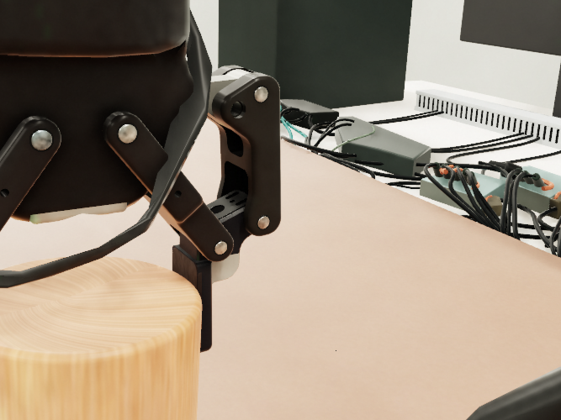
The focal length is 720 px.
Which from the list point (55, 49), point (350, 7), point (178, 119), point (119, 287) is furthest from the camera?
point (350, 7)

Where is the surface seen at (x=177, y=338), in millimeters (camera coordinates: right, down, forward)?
(-32, 41, 229)

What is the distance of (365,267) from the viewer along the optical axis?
2.082ft

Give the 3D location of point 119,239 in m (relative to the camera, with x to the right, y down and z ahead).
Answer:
(-0.049, 0.009, 0.219)

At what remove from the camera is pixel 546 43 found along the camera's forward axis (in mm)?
1310

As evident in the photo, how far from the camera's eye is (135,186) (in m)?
0.236

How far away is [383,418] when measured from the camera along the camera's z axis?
42.1 centimetres

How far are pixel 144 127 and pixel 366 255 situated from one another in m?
0.458

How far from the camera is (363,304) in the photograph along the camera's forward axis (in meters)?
0.564

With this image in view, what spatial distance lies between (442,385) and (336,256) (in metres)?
0.217

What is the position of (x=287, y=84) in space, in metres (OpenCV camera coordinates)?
(0.013, -0.228, 1.313)

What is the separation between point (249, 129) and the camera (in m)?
0.250

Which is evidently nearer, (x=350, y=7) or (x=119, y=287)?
(x=119, y=287)

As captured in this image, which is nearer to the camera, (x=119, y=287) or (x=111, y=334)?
(x=111, y=334)

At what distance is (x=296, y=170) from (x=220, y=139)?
65.5cm

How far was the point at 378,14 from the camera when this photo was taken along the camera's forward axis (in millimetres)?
1414

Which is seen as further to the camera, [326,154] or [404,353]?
[326,154]

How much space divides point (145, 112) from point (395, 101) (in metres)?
1.335

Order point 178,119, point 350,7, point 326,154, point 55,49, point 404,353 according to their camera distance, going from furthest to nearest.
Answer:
1. point 350,7
2. point 326,154
3. point 404,353
4. point 178,119
5. point 55,49

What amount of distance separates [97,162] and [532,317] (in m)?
0.424

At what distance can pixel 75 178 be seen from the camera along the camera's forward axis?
0.224m

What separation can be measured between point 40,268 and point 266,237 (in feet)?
1.604

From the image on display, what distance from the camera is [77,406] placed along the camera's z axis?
8.43 inches
